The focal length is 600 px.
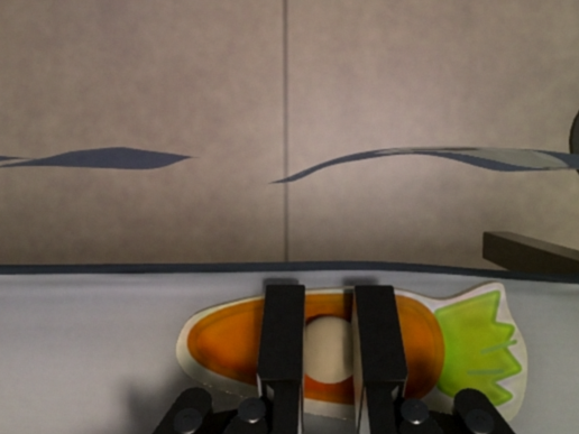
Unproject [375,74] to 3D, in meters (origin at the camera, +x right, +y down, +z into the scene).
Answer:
(0.122, -0.202, 0.856)

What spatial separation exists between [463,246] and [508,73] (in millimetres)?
253

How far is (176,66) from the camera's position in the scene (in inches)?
34.09

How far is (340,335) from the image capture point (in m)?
0.12

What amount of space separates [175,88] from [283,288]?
79.6cm

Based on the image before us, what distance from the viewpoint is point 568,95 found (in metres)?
0.85

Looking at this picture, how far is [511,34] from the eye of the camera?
846mm

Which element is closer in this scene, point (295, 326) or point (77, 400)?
point (295, 326)

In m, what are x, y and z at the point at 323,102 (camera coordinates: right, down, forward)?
(0.049, -0.163, 0.861)

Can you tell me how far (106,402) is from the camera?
131 mm

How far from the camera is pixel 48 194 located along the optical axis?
2.902 feet

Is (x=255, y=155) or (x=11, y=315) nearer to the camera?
(x=11, y=315)

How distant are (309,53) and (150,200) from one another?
1.012ft

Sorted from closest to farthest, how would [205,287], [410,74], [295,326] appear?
[295,326] < [205,287] < [410,74]

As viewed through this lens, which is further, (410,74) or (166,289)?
(410,74)

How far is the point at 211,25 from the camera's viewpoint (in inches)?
33.88

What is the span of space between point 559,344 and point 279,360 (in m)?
0.06

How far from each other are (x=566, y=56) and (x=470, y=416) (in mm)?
873

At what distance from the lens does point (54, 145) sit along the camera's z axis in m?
0.88

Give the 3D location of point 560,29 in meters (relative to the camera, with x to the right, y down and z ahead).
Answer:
(0.381, -0.263, 0.843)

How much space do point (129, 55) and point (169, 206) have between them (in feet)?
0.72

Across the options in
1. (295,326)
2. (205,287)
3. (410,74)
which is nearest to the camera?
(295,326)

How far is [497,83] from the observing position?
0.85m
